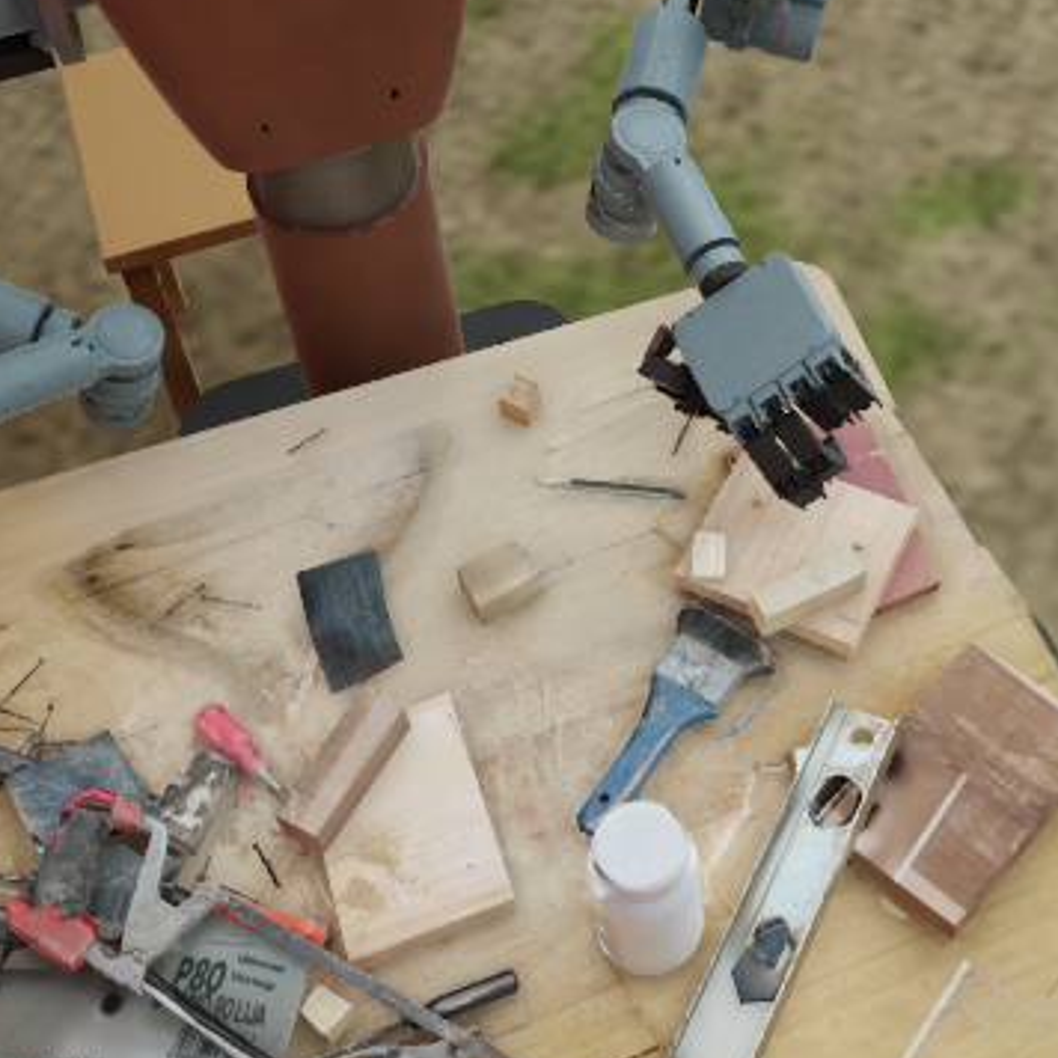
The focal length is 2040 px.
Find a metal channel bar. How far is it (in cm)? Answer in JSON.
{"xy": [783, 884], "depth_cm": 143.0}
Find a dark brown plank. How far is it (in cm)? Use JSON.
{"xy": [991, 806], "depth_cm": 145.6}
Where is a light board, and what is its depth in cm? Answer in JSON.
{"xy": [423, 809], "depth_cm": 149.3}
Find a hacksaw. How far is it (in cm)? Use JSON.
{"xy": [153, 922], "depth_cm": 142.1}
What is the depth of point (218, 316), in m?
2.751
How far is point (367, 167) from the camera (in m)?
1.663
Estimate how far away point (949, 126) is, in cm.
290.8
